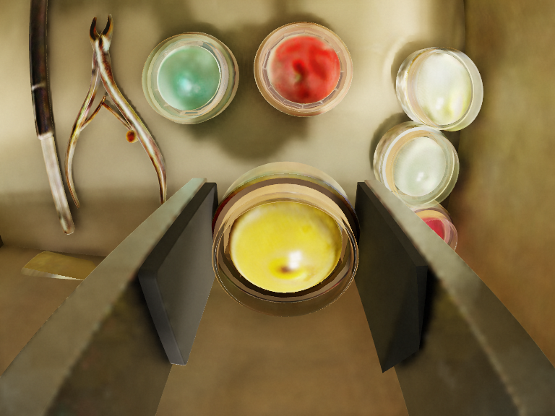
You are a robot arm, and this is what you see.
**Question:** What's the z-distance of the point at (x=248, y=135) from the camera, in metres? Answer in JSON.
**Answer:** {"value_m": 0.122}

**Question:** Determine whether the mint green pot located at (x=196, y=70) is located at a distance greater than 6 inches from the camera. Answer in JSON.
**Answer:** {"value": false}

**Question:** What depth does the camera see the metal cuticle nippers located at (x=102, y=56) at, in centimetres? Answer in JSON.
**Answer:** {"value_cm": 10.1}

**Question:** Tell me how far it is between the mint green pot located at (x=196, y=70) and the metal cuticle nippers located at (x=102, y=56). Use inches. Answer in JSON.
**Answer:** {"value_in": 2.1}

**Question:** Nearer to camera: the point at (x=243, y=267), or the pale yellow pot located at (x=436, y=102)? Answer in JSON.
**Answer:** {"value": "point at (x=243, y=267)"}

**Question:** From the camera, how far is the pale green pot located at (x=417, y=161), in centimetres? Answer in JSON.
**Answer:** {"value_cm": 10.7}

